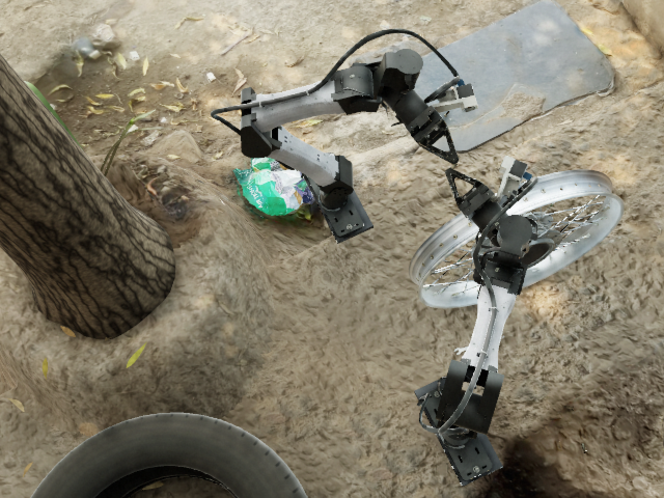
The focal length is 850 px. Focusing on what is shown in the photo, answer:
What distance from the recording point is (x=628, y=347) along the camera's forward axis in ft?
6.62

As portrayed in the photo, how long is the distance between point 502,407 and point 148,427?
828 millimetres

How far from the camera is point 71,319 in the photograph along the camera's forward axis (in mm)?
2009

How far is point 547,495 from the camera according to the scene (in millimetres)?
1897

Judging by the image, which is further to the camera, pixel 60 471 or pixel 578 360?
pixel 578 360

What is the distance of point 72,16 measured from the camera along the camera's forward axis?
9.250ft

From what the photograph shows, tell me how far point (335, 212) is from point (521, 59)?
885 mm

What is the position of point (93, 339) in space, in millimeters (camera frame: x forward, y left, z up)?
(2023, 567, -216)

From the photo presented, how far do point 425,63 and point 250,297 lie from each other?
0.95m

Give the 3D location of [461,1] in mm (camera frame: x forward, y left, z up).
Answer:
(2755, -420, 805)

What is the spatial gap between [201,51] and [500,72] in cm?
95.7

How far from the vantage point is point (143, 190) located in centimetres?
217.4

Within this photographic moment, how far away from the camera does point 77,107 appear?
268.5 centimetres

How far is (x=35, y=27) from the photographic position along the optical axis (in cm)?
280.4

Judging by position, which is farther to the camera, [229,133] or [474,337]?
[229,133]

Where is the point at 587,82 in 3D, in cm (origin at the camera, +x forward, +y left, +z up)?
(247.0, -74.6, 48.6)

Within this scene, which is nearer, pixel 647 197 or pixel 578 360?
pixel 578 360

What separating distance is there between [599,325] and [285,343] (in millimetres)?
760

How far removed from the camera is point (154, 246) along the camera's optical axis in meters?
2.02

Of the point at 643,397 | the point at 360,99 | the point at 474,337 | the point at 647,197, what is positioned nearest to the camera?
the point at 474,337

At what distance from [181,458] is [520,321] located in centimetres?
89.7

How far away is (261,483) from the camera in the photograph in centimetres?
157.2

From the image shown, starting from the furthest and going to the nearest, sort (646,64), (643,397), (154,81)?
(154,81) > (646,64) > (643,397)
